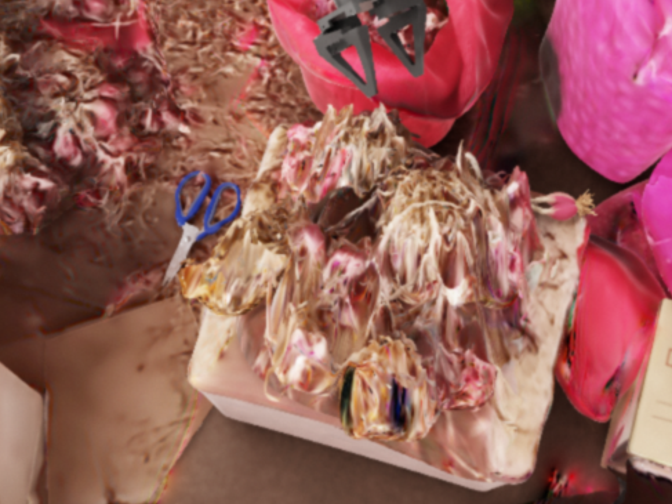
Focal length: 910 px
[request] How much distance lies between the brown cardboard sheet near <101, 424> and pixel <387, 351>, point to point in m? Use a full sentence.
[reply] The real-world distance between the brown cardboard sheet near <101, 424> and pixel <387, 351> is approximately 0.62 m.
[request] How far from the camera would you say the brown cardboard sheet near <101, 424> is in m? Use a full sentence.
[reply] The camera is separated from the brown cardboard sheet near <101, 424> by 1.40 m.
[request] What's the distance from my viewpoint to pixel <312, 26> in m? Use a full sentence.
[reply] Pixel <312, 26> lies at roughly 1.31 m from the camera.
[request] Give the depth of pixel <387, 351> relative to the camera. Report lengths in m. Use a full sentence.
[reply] The distance between the lens and pixel <387, 351> is 0.98 m.
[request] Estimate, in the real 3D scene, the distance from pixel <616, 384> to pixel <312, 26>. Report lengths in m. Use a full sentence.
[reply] The direct distance between pixel <616, 384> and pixel <312, 26> works out to 0.66 m.
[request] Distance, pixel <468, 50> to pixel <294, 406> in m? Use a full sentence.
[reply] The estimated distance from pixel <294, 406> to pixel <468, 50> is 0.56 m.
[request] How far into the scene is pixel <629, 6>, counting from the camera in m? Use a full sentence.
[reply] Along the camera's viewing axis, pixel <629, 6> is 1.16 m out.
